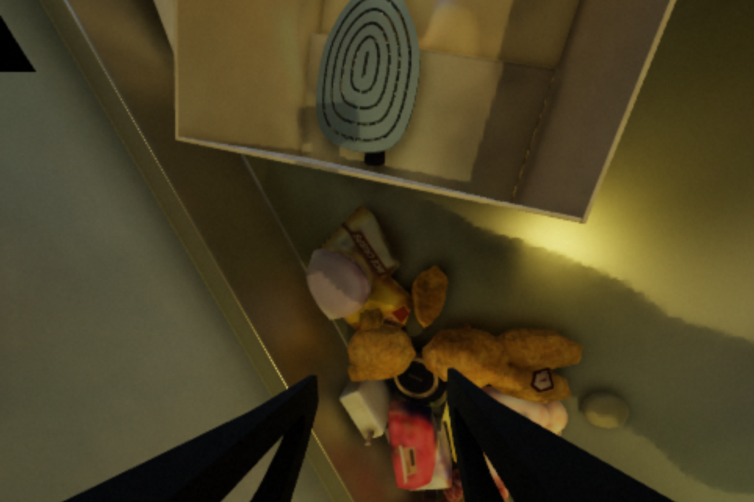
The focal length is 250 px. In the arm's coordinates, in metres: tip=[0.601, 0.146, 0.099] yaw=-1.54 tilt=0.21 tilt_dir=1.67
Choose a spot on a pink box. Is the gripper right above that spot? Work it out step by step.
Pink box: pixel (410, 457)
Where the gripper would land: (424, 275)
Offset right in the image ≈ -0.006 m
Offset up in the image ≈ -0.193 m
Image right, in the arm's axes = (cos(yaw), sin(yaw)) = (cos(-1.54), sin(-1.54)) = (0.031, -1.000)
Image up, in the arm's axes = (-sin(yaw), cos(yaw)) = (1.000, 0.031)
Move = offset right · image right + offset up · image up = -0.006 · (0.031, -1.000) + (-0.193) · (1.000, 0.031) = (-0.193, 0.000) m
Goal = tip + move = (0.601, 0.146) + (-0.193, 0.000) = (0.408, 0.146) m
Distance to move = √((-0.193)² + 0.000²) = 0.193 m
Lined up (within 0.02 m)? 0.193 ≥ 0.02, so no
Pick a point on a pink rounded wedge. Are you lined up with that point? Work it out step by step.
Pink rounded wedge: pixel (351, 293)
Where the gripper would land: (424, 275)
Offset right in the image ≈ -0.069 m
Offset up in the image ≈ -0.016 m
Image right, in the arm's axes = (cos(yaw), sin(yaw)) = (cos(-1.54), sin(-1.54)) = (0.031, -1.000)
Image up, in the arm's axes = (-sin(yaw), cos(yaw)) = (1.000, 0.031)
Move = offset right · image right + offset up · image up = -0.069 · (0.031, -1.000) + (-0.016) · (1.000, 0.031) = (-0.018, 0.069) m
Goal = tip + move = (0.601, 0.146) + (-0.018, 0.069) = (0.583, 0.215) m
Distance to move = √((-0.018)² + 0.069²) = 0.071 m
Lined up (within 0.02 m)? 0.071 ≥ 0.02, so no
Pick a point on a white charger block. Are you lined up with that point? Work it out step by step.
White charger block: pixel (365, 401)
Where the gripper would land: (424, 275)
Offset right in the image ≈ -0.053 m
Offset up in the image ≈ -0.126 m
Image right, in the arm's axes = (cos(yaw), sin(yaw)) = (cos(-1.54), sin(-1.54)) = (0.031, -1.000)
Image up, in the arm's axes = (-sin(yaw), cos(yaw)) = (1.000, 0.031)
Move = offset right · image right + offset up · image up = -0.053 · (0.031, -1.000) + (-0.126) · (1.000, 0.031) = (-0.128, 0.049) m
Goal = tip + move = (0.601, 0.146) + (-0.128, 0.049) = (0.473, 0.195) m
Distance to move = √((-0.128)² + 0.049²) = 0.137 m
Lined up (within 0.02 m)? 0.137 ≥ 0.02, so no
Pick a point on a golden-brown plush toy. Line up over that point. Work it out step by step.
Golden-brown plush toy: pixel (510, 369)
Where the gripper would land: (424, 275)
Offset right in the image ≈ 0.089 m
Offset up in the image ≈ -0.092 m
Image right, in the arm's axes = (cos(yaw), sin(yaw)) = (cos(-1.54), sin(-1.54)) = (0.031, -1.000)
Image up, in the arm's axes = (-sin(yaw), cos(yaw)) = (1.000, 0.031)
Move = offset right · image right + offset up · image up = 0.089 · (0.031, -1.000) + (-0.092) · (1.000, 0.031) = (-0.089, -0.092) m
Goal = tip + move = (0.601, 0.146) + (-0.089, -0.092) = (0.512, 0.054) m
Distance to move = √((-0.089)² + (-0.092)²) = 0.128 m
Lined up to begin with (within 0.02 m)? 0.128 ≥ 0.02, so no
